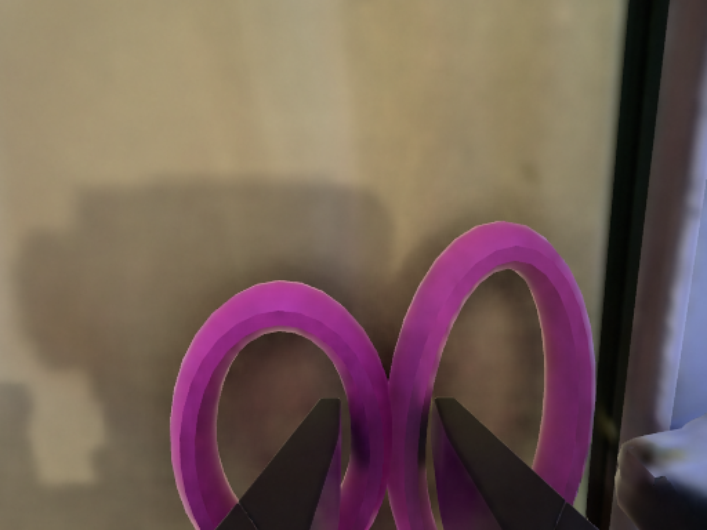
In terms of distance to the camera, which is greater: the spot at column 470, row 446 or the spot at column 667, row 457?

the spot at column 667, row 457

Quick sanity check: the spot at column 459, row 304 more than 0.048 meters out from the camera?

yes

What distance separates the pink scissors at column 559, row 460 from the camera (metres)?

about 0.104 meters

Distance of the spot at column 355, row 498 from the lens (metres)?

about 0.101 meters

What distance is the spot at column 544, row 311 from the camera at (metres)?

about 0.097 meters

